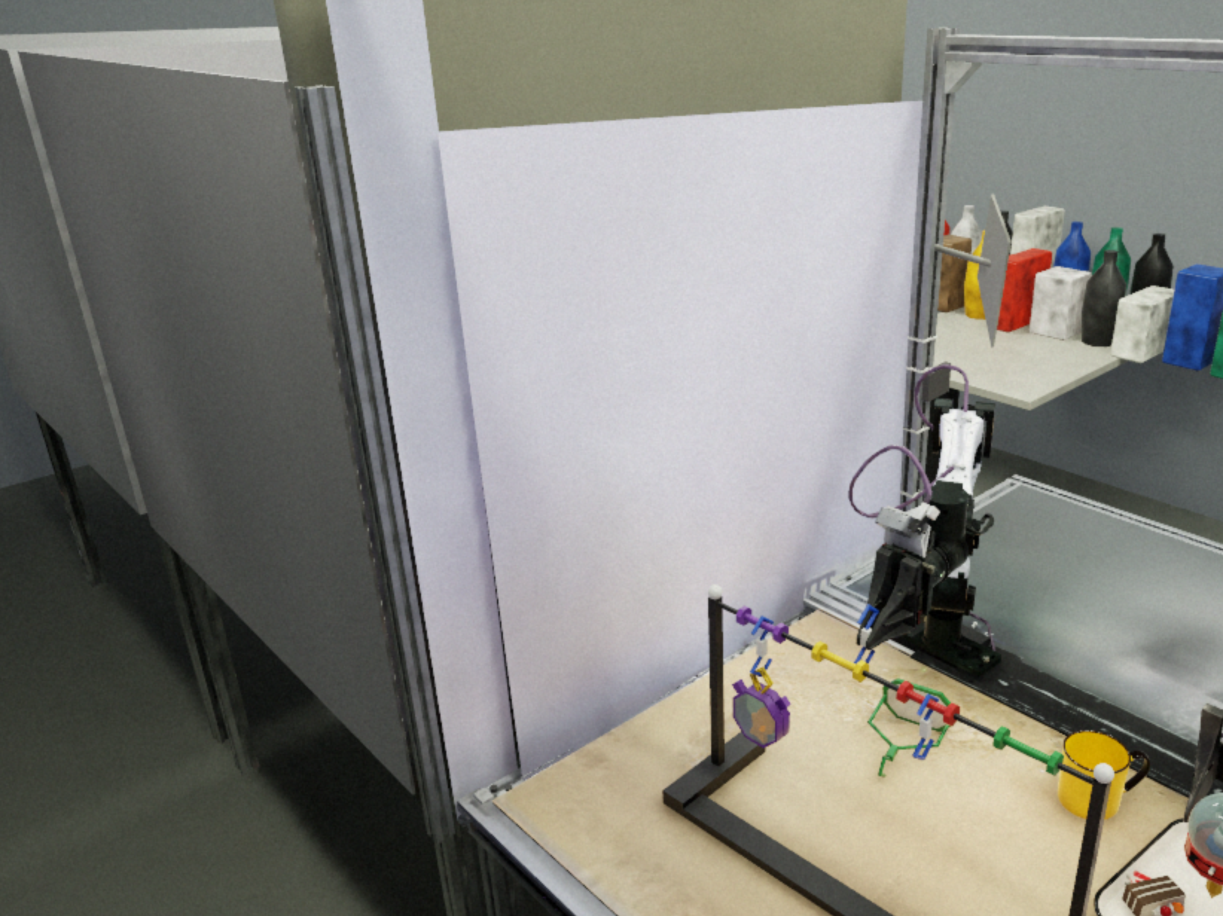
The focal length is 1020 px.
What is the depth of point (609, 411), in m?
1.461
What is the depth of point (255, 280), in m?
1.370
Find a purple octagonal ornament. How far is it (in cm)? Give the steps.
Location: (758, 717)
Endpoints: (747, 687), (779, 739)
Span in the image = √((779 - 747)² + (739 - 687)²) = 61 px
Physical span ≈ 8.1 cm
Distance = focal length × physical span / span in the image = 1020 × 8.1 / 61 = 135.4 cm
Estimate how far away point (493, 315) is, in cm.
127.9
